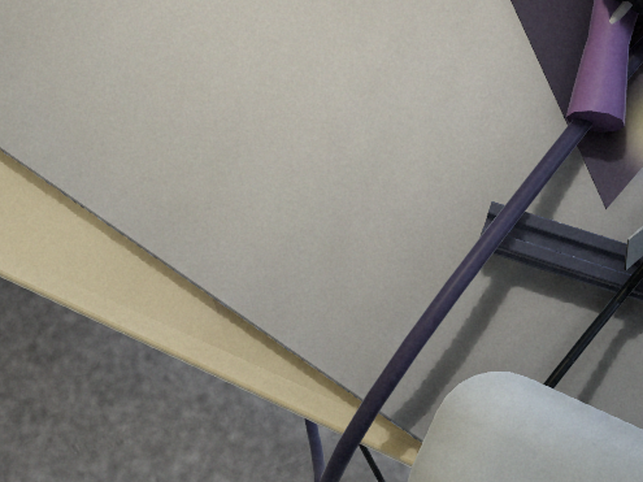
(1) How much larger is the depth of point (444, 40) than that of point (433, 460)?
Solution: approx. 5 inches
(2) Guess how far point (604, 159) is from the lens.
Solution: approx. 24 inches
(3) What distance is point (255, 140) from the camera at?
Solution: approx. 24 inches
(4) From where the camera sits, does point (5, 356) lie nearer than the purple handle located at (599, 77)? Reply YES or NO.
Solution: NO
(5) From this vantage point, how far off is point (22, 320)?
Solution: approx. 53 inches
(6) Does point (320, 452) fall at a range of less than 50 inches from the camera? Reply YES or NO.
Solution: YES
